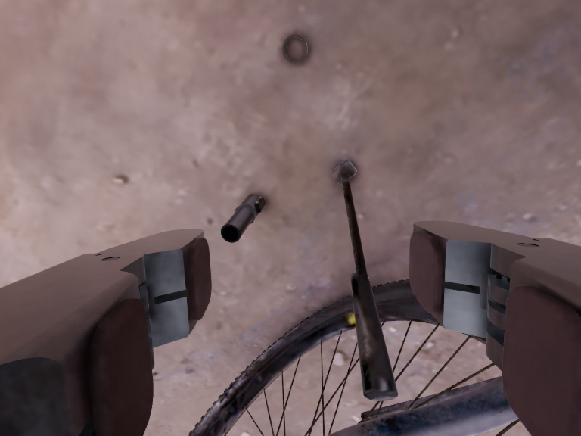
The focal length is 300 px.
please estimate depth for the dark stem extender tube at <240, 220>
From where the picture was taken, the dark stem extender tube at <240, 220> is about 41.8 cm away.

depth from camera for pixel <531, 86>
The camera sees pixel <531, 86> at a depth of 36.8 cm.

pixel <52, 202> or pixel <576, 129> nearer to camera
Between pixel <52, 202> and pixel <576, 129>, the one more in the foreground is pixel <576, 129>.

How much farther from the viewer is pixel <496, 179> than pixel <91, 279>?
Relative to the camera, pixel <496, 179> is deeper than pixel <91, 279> by 35.2 cm.

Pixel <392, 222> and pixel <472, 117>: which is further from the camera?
Of pixel <392, 222> and pixel <472, 117>, the one sitting further away is pixel <392, 222>.

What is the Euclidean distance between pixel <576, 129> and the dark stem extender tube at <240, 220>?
The 3D distance between pixel <576, 129> and the dark stem extender tube at <240, 220> comes to 45.0 cm.

